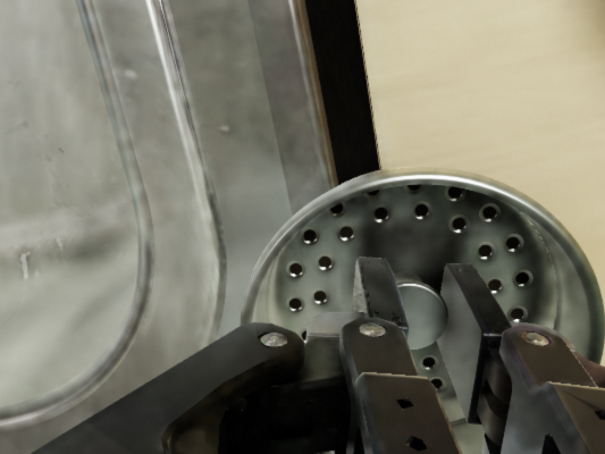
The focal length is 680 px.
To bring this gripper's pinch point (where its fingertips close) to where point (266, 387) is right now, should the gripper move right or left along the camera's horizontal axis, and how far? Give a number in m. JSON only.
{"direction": "left", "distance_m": 0.033}

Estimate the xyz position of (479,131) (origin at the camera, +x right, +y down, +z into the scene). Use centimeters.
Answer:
(5.8, -3.1, 22.5)

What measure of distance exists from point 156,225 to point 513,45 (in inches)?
5.32

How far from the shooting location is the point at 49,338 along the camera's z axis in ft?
1.10

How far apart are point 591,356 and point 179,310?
5.99 inches

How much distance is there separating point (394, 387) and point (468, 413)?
0.05m

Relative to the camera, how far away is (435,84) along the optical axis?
22.1 centimetres

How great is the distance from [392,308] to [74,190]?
1.010ft

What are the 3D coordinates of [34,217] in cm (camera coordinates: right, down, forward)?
(-16.2, -0.6, 40.9)

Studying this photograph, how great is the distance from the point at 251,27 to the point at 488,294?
0.406ft

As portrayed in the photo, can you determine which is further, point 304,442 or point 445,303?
point 445,303

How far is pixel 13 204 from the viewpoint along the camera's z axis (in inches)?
16.05

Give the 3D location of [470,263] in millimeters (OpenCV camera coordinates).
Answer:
(42, 9, 173)

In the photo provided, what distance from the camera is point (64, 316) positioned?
1.177 feet

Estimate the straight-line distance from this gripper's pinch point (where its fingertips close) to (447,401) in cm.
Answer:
3.5

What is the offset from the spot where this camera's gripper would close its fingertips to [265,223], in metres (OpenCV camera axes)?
(-0.040, -0.019, 0.076)

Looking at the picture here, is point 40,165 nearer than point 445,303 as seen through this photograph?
No

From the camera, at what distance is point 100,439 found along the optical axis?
0.292 feet

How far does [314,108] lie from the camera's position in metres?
0.23

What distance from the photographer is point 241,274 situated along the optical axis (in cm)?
25.3

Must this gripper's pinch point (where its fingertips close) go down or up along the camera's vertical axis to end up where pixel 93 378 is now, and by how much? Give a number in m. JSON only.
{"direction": "down", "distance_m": 0.043}

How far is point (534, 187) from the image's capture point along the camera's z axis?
230 mm

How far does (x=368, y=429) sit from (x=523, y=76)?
161 millimetres

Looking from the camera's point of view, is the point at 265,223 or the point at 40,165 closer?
the point at 265,223

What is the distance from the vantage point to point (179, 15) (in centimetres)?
22.3

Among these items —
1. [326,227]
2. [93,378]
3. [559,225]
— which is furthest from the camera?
[93,378]

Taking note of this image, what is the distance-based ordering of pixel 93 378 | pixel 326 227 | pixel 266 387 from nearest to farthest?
pixel 266 387
pixel 326 227
pixel 93 378
